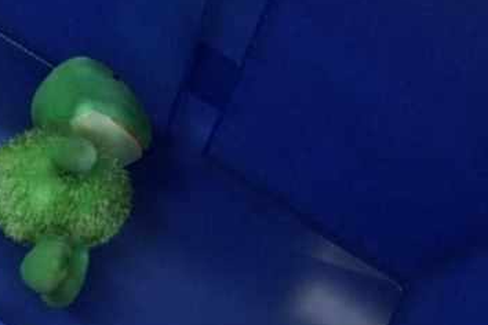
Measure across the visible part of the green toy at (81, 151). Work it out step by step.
True span ≈ 5.9 cm
Edges: (20, 242), (126, 85)
Span in pixels = √((126 − 20)² + (242 − 85)²) = 189 px
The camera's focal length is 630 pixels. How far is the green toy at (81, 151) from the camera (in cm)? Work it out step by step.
Distance from the camera = focal length × true span ÷ span in pixels = 630 × 5.9 ÷ 189 = 19.7 cm
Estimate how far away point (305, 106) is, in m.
0.190
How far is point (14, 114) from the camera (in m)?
0.224
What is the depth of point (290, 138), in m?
0.205
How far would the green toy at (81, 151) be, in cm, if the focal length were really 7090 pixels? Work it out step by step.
Distance from the camera = focal length × true span ÷ span in pixels = 7090 × 5.9 ÷ 189 = 221.3 cm
